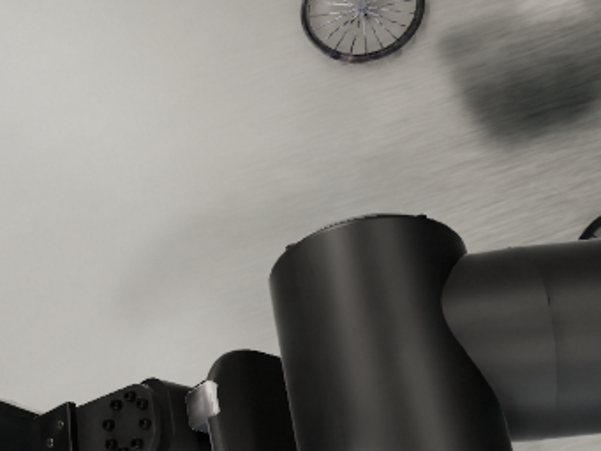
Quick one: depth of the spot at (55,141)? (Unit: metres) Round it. 1.3 m
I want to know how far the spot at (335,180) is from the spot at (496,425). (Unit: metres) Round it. 0.4 m
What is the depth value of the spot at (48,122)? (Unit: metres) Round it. 1.4 m
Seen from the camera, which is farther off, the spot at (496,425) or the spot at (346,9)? the spot at (346,9)
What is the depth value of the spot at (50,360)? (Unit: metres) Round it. 1.3 m
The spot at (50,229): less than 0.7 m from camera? no
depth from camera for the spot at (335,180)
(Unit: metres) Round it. 1.3 m
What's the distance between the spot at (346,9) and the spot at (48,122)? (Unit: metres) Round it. 0.2 m
